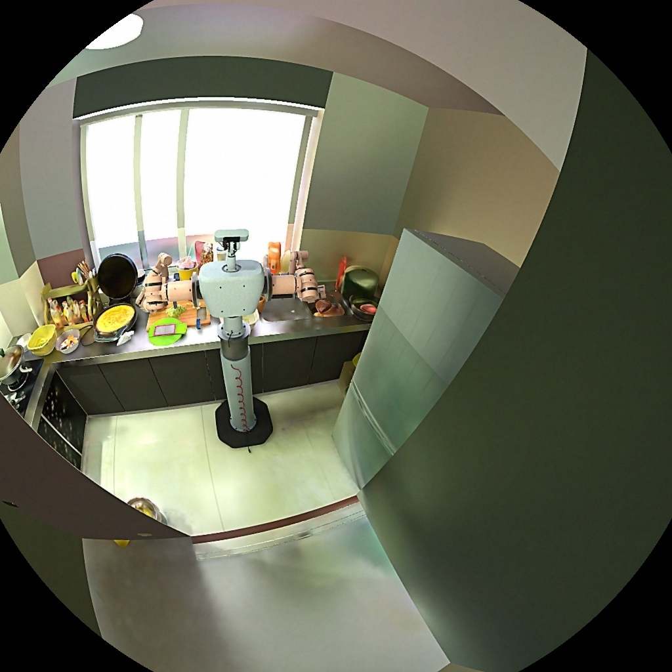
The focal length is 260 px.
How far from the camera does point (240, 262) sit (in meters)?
1.163

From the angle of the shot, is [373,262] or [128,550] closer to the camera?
[128,550]

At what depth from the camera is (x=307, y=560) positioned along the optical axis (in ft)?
4.039

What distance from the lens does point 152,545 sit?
1012mm

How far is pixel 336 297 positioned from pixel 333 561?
201.3 centimetres

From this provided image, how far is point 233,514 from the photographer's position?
1367mm

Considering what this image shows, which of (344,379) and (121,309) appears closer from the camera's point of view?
(121,309)

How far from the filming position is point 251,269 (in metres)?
1.124

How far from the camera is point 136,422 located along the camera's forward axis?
163.5 centimetres

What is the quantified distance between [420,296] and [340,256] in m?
1.376

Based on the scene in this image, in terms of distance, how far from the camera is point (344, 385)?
2.311 m

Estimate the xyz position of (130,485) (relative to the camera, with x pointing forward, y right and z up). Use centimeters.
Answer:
(125.7, -146.7, -106.4)

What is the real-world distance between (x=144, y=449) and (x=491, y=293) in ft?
7.578

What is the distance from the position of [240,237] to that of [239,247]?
0.048 meters

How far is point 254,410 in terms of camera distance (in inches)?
79.17

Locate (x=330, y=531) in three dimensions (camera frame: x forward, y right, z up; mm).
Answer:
(1416, -37, -1301)

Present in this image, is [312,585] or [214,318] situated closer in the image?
[312,585]
